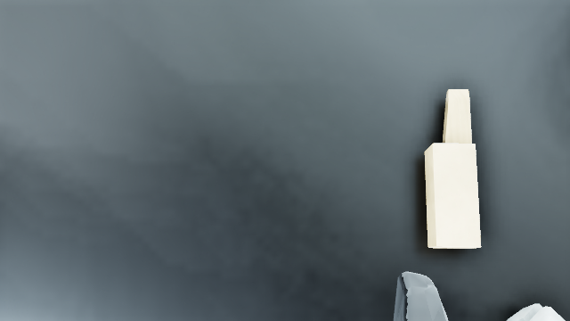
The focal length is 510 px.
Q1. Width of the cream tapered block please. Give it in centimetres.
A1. 1.7 centimeters

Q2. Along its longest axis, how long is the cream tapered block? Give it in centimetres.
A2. 5.3 centimeters

